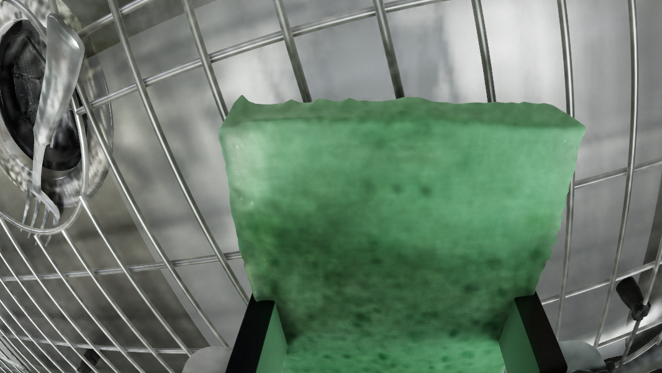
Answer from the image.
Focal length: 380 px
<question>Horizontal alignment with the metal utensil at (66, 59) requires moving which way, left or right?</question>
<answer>Left</answer>
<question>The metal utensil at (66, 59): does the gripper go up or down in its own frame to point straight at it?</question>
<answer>Up</answer>
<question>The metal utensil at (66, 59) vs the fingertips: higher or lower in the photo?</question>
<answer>Higher</answer>
